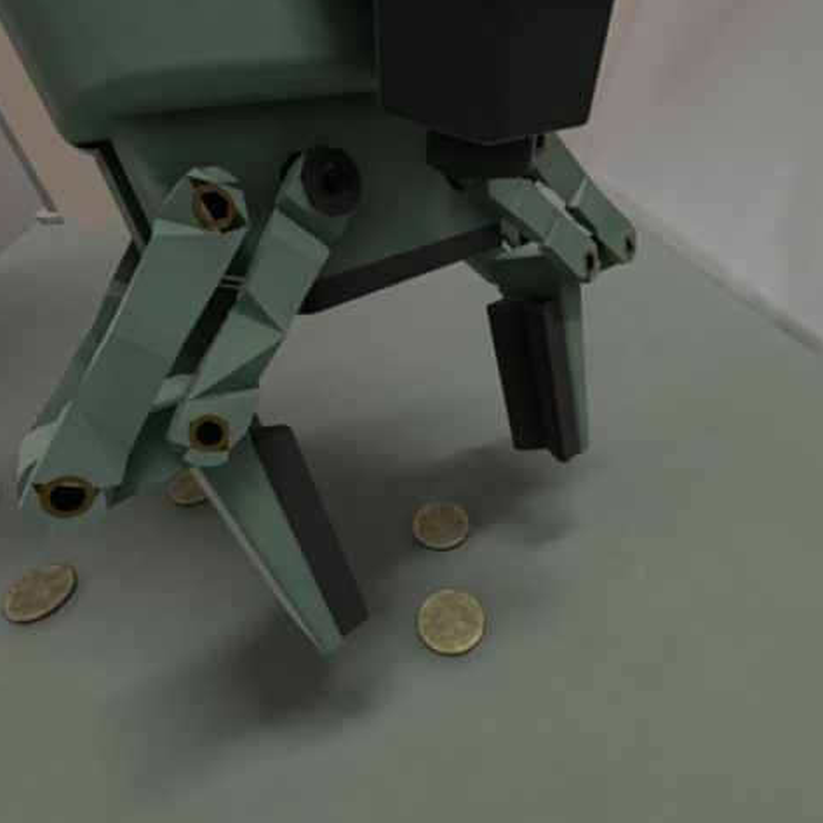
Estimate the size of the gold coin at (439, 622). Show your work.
Physical span ≈ 2.2 cm
Edge pixels: (415, 622), (485, 622)
Span in pixels = 485 - 415 = 70 px
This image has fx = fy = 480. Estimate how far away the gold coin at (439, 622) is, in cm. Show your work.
Depth = focal length * physical span / span in pixels = 480 * 2.2 / 70 = 15.1 cm
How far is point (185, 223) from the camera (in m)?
0.07
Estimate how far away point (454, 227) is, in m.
0.10
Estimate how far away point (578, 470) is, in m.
0.20
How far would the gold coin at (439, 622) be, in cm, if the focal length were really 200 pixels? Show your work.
Depth = focal length * physical span / span in pixels = 200 * 2.2 / 70 = 6.3 cm
